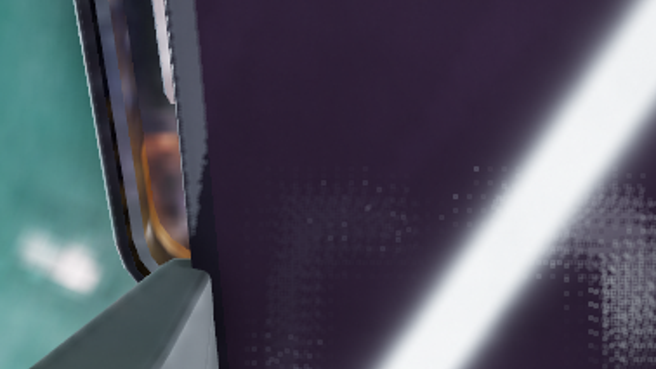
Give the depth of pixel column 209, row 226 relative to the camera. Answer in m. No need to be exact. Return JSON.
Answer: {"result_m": 0.08}
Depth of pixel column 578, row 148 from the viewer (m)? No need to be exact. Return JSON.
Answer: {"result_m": 0.07}
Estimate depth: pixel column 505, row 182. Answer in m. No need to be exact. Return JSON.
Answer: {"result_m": 0.08}
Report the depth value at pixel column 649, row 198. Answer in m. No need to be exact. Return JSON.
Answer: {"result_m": 0.08}
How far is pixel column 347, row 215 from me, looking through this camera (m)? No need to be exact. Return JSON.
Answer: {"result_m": 0.08}
